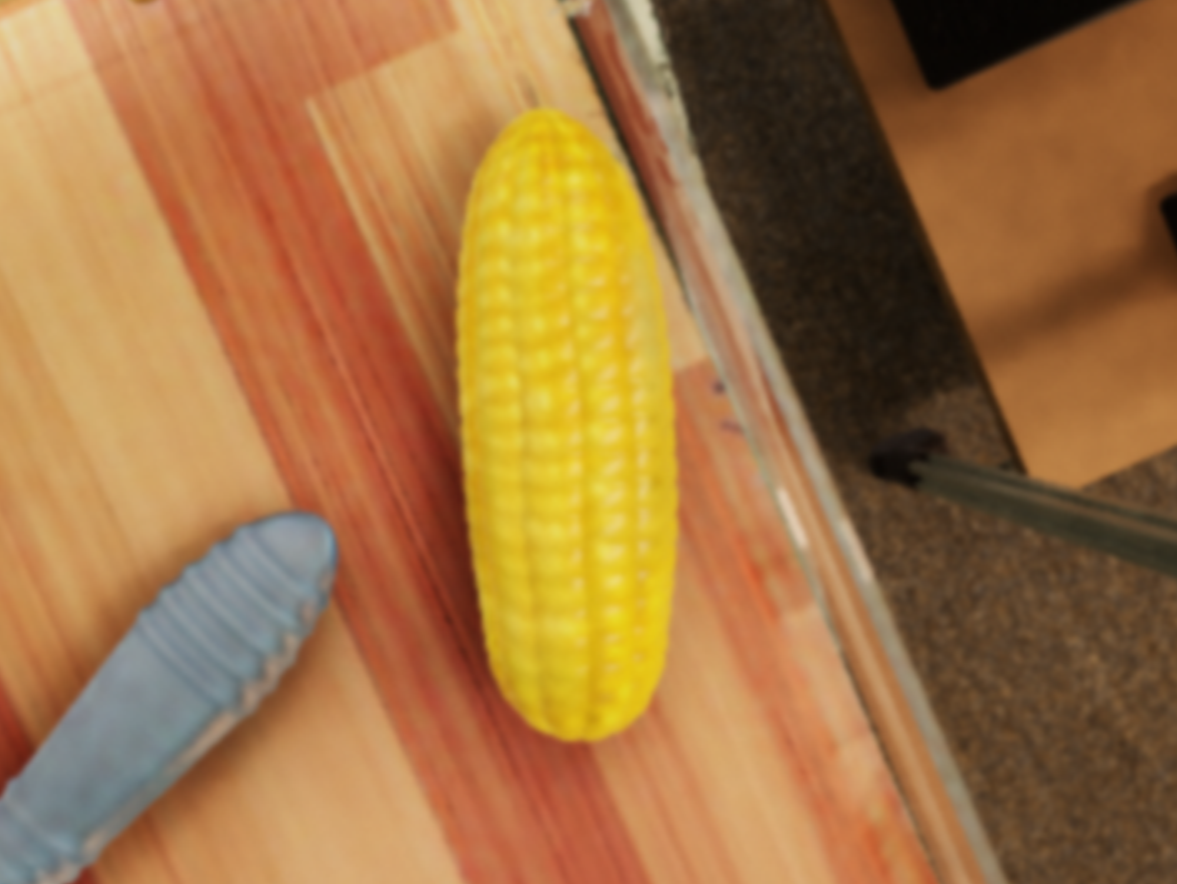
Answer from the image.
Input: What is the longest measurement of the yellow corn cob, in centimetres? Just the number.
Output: 9
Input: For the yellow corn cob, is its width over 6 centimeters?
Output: No.
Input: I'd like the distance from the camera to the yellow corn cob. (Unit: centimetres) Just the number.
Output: 14
